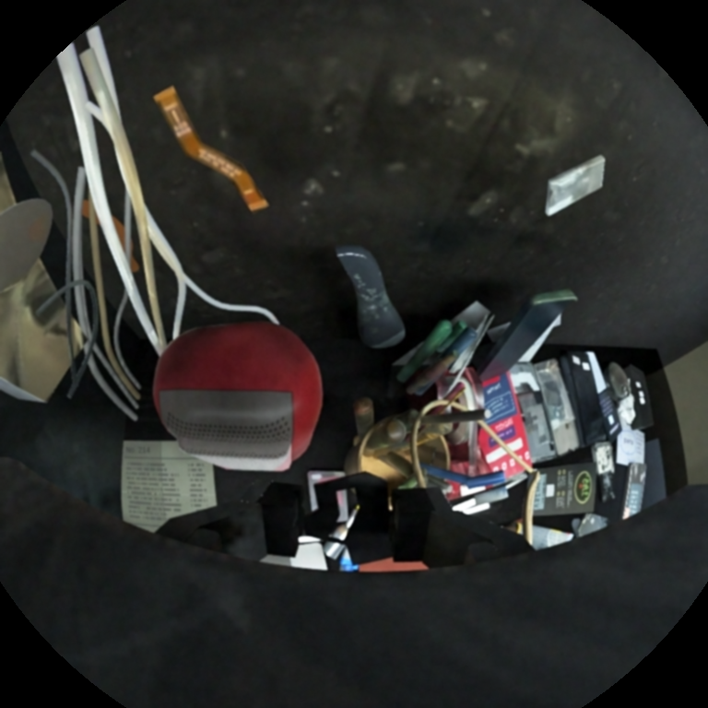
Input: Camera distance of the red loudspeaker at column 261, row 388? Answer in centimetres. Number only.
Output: 17.6
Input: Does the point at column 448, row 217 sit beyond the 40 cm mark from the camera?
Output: no
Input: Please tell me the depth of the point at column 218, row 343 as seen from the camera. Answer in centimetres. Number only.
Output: 18.3
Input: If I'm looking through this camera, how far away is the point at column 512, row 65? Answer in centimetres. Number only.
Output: 9.3
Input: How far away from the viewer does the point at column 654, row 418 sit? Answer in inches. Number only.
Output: 18.9
